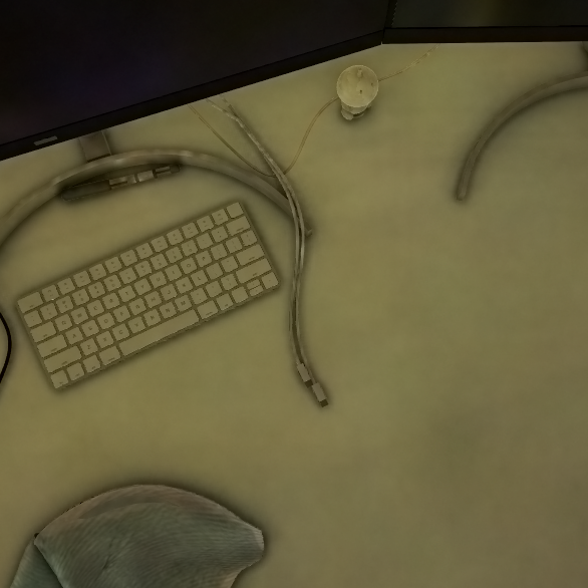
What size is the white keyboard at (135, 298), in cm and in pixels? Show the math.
Physical span: about 27.8 cm
Edges: (34, 346), (260, 241)
Span in the image = sqrt((260 - 34)^2 + (346 - 241)^2) = 249 px
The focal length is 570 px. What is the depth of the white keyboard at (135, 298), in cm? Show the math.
Distance = focal length * physical span / span in the image = 570 * 27.8 / 249 = 63.6 cm
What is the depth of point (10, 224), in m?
0.652
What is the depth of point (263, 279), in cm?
65.6
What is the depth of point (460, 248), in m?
0.677
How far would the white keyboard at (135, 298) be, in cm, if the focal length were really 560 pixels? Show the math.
Distance = focal length * physical span / span in the image = 560 * 27.8 / 249 = 62.5 cm
